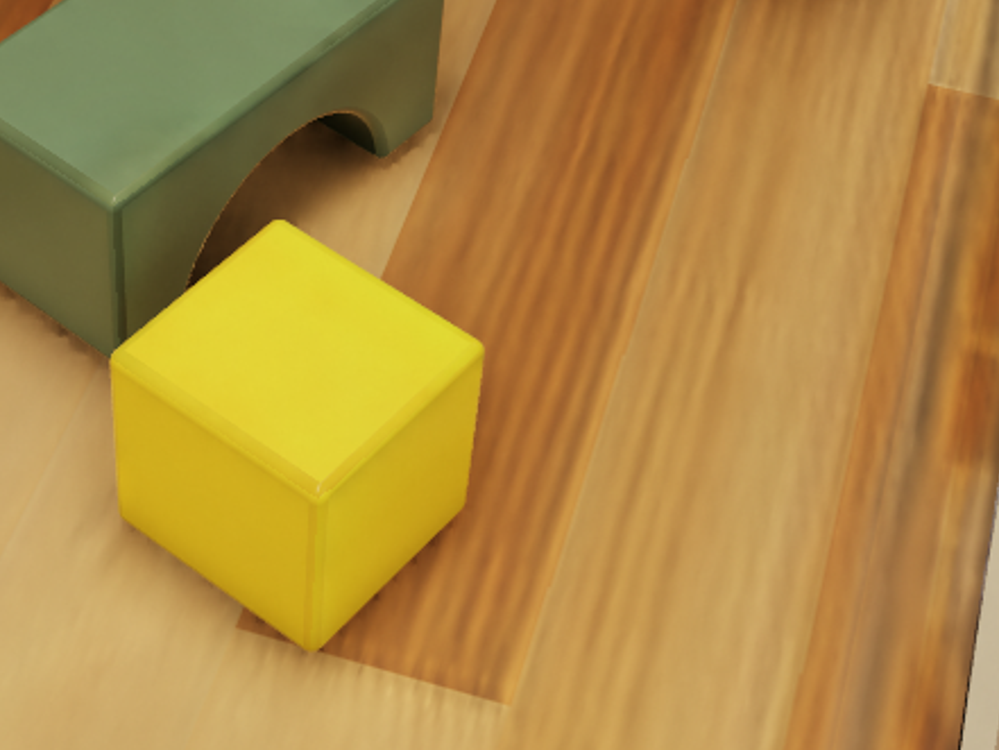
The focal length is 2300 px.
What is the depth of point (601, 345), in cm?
28.5
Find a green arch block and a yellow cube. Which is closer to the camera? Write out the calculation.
Green arch block: pixel (123, 82), depth ≈ 27.1 cm
Yellow cube: pixel (263, 431), depth ≈ 23.7 cm
Depths: 23.7 < 27.1
Closer: yellow cube
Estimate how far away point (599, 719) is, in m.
0.249
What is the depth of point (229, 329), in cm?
24.7
